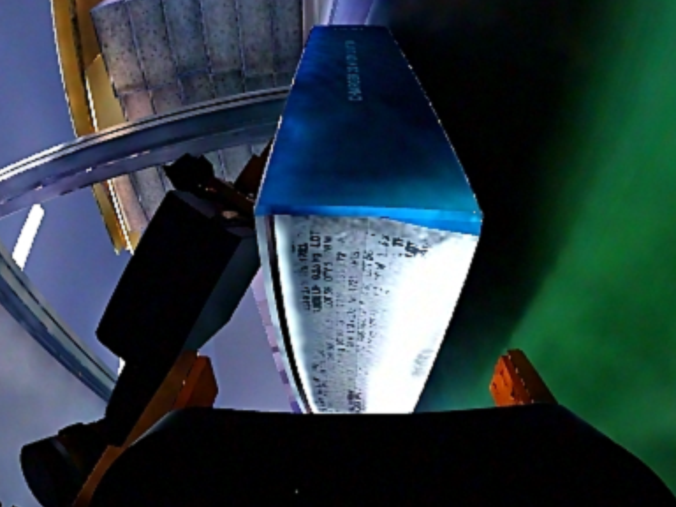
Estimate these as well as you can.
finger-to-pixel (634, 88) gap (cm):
10.1
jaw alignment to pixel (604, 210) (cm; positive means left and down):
-7.0, -4.0
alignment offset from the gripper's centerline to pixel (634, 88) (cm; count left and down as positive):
-6.8, -7.5
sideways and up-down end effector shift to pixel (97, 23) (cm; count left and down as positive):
25.6, -17.4
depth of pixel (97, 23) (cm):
26.1
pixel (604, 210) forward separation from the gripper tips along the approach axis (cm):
1.6
